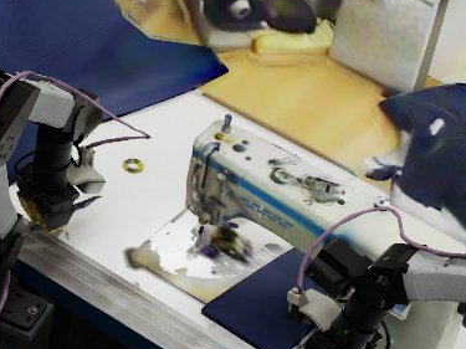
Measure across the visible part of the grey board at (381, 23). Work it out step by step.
Actual span ~ 19.0 cm
Endpoints: (338, 11), (437, 40)
Span in pixels = sqrt((437 - 338)**2 + (40 - 11)**2) = 103 px
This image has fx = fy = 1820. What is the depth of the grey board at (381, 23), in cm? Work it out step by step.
Depth = focal length * actual span / span in pixels = 1820 * 19.0 / 103 = 335.7 cm
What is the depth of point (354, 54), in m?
3.334
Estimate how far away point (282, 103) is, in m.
3.275
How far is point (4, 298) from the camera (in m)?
2.747
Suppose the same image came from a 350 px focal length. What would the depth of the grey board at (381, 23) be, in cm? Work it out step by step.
Depth = focal length * actual span / span in pixels = 350 * 19.0 / 103 = 64.6 cm
